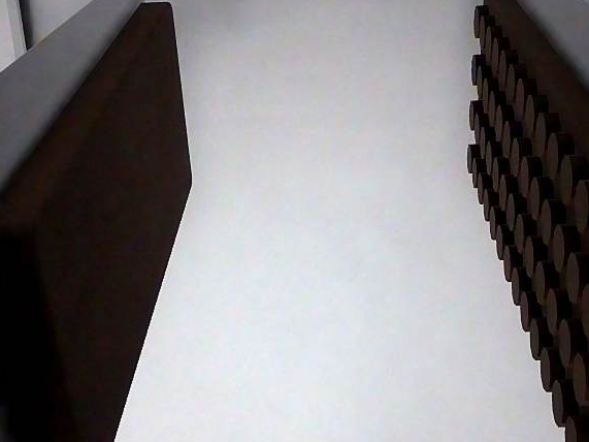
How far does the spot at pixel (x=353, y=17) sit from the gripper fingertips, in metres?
0.032 m

